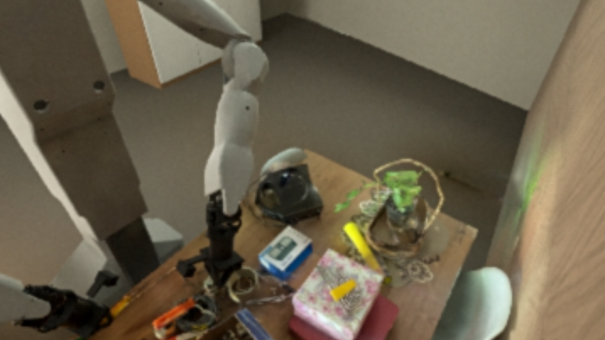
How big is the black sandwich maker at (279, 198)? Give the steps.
True size ≈ 22.0 cm
Edges: (255, 204), (317, 190)
Size in the image = √((317 - 255)² + (204 - 190)²) = 64 px
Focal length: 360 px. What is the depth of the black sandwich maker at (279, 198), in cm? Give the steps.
Depth = focal length × true size / size in the image = 360 × 22.0 / 64 = 123.8 cm
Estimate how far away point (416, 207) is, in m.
1.359
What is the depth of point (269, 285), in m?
1.077
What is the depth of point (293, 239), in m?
1.139
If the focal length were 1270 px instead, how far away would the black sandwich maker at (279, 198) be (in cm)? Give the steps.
Depth = focal length × true size / size in the image = 1270 × 22.0 / 64 = 436.6 cm
